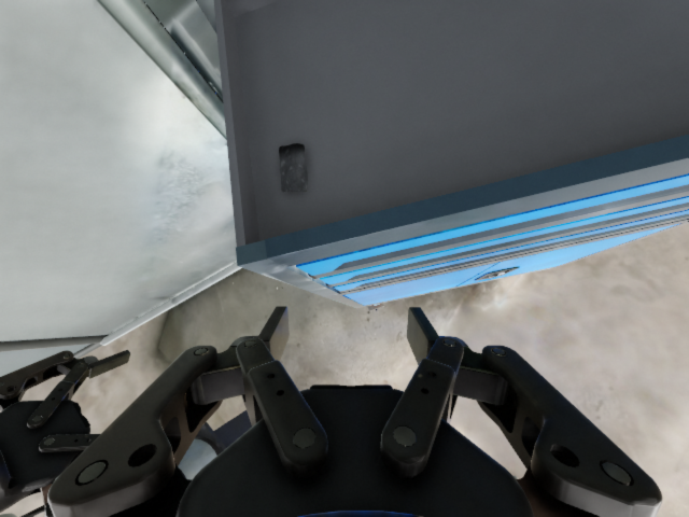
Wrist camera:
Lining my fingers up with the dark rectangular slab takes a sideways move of 5.6 cm left.
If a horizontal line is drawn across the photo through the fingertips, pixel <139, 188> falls above it.
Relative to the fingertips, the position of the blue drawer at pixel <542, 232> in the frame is higher.
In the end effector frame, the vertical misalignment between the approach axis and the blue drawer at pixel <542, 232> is 1.7 cm up.
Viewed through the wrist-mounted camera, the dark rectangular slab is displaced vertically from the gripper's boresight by 9.5 cm up.
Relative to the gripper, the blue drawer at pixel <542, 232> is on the right.
